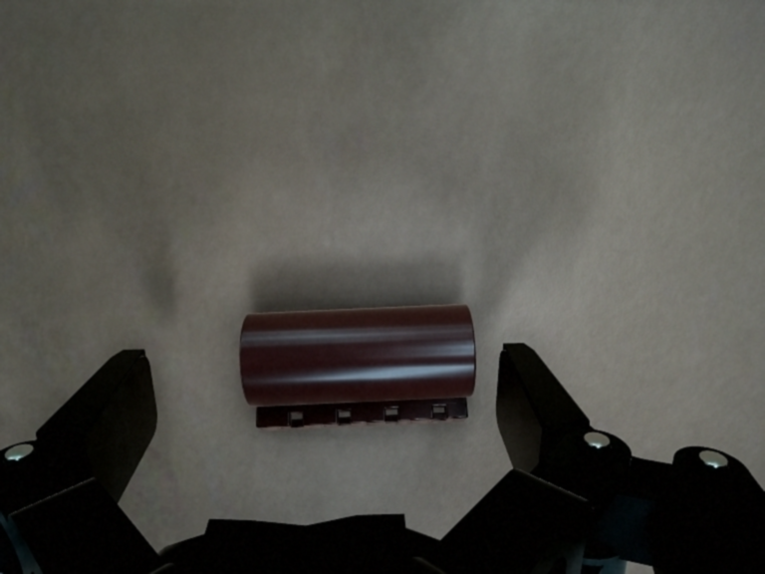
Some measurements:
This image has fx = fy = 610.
the dark maroon hollow cylinder aperture needed ... 0.033 m.
the dark maroon hollow cylinder longest visible dimension ... 0.061 m.
